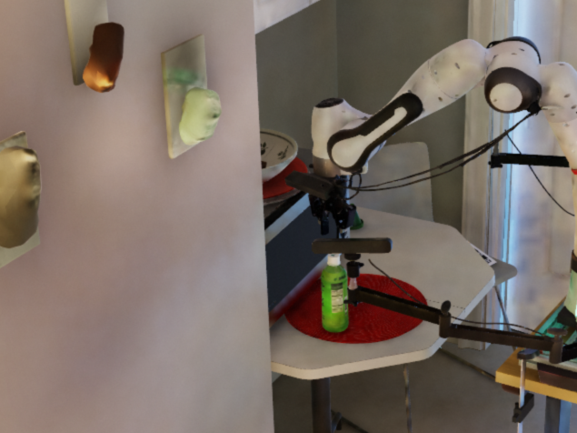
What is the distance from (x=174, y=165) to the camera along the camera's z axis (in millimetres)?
2673

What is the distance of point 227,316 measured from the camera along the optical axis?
9.770 feet

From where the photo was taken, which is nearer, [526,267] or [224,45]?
[224,45]

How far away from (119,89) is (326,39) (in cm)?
199.3

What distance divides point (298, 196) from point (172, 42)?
2.826 ft

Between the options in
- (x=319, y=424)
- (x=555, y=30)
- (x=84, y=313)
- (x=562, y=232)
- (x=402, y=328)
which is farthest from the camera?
(x=562, y=232)

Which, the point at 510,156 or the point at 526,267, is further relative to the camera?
the point at 526,267

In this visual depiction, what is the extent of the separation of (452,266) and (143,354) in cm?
120.3

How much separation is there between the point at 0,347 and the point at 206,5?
82.7cm

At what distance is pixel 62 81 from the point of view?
2316mm

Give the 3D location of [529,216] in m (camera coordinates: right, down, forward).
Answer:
(0.833, -0.002, 4.511)

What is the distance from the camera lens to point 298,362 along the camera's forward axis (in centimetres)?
319.7

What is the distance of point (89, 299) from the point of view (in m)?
2.508

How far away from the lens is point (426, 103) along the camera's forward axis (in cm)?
289.5

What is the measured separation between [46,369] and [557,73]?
1.245 m

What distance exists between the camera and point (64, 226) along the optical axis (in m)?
2.398

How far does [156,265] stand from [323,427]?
1.284 m

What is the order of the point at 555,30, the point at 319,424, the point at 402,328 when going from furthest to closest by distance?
1. the point at 555,30
2. the point at 319,424
3. the point at 402,328

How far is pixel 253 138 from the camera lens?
9.607 ft

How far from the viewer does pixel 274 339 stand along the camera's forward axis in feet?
10.826

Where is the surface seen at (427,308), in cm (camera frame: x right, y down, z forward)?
(29.1, 19.3, 273.8)

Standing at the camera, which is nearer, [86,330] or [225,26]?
[86,330]

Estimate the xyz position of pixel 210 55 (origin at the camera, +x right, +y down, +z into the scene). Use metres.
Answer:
(-0.162, -0.335, 2.713)
